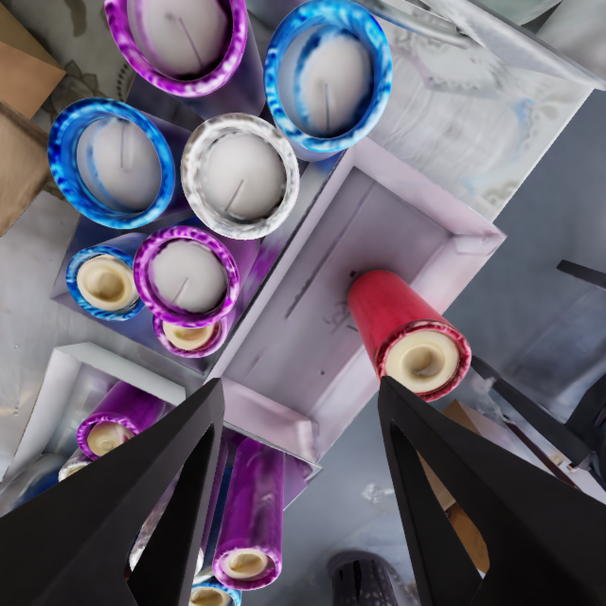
Check which of the tall purple candle at [262, 526] and the red cylinder at [384, 317] is farther from the camera.
Answer: the tall purple candle
I need to know: is point [281, 263] nearer the camera than point [19, 144] is? (yes/no)
Answer: no
Which one is farther, camera-wise: point [537, 30] or point [474, 579]?
Answer: point [537, 30]
Can you tell if point [470, 21] is closer to the camera than the blue candle at [144, 152]? (yes/no)
Answer: yes
Find which of the silver candle at [222, 163] and point [271, 15] lies farther from the camera.
Answer: point [271, 15]
dist the red cylinder at [384, 317] to the tall purple candle at [262, 526]?
Answer: 18.9 cm
Depth to point [164, 144], please.
Answer: 13.3 cm
How far would I have to move to get from the silver candle at [222, 163] to point [281, 263] in a straight line?
Answer: 9.7 cm
